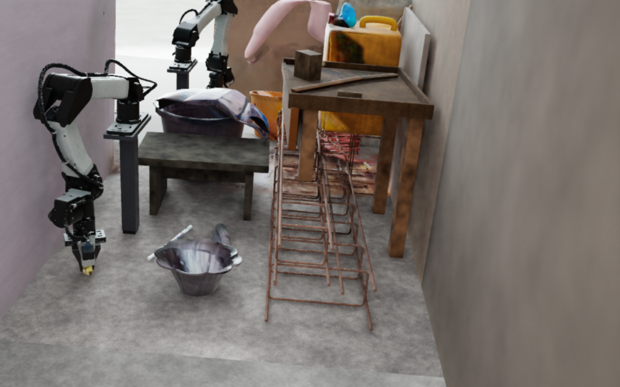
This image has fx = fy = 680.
Query: I want to know how far the grey flower pot at (191, 268) is from the camera.
Result: about 1.84 metres
Query: Find the distance between the brown wooden furniture at (301, 110) and the camera.
Result: about 2.20 metres
Query: Which one's nearer, the rusty rebar grid at (280, 214) or the rectangular block at (309, 72)?
Result: the rusty rebar grid
